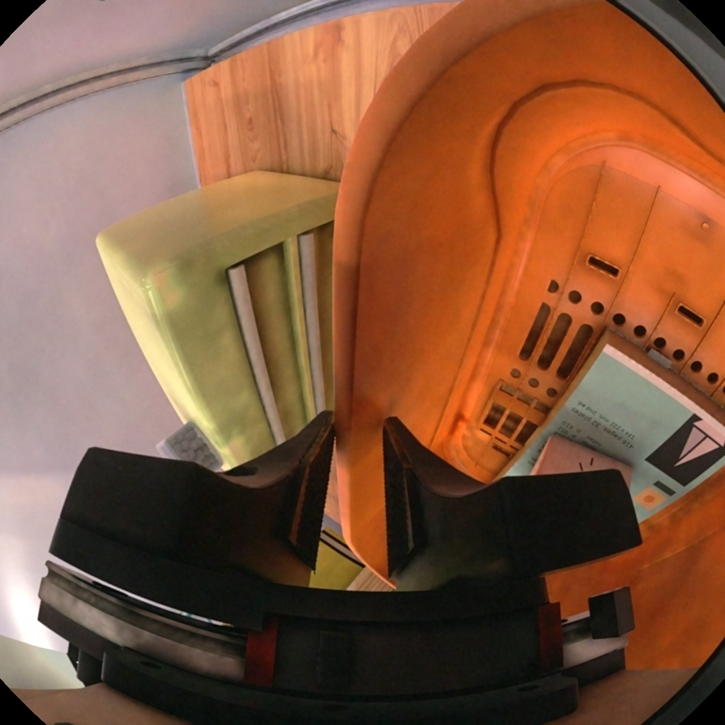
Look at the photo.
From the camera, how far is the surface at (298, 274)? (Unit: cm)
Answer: 23.6 centimeters
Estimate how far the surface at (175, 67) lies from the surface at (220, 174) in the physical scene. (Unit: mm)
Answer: 182 millimeters
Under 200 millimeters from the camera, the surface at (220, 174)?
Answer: nope
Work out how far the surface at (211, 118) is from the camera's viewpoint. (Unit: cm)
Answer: 30.5 centimeters
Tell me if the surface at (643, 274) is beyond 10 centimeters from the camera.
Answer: yep
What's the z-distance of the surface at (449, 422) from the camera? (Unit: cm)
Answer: 29.4 centimeters
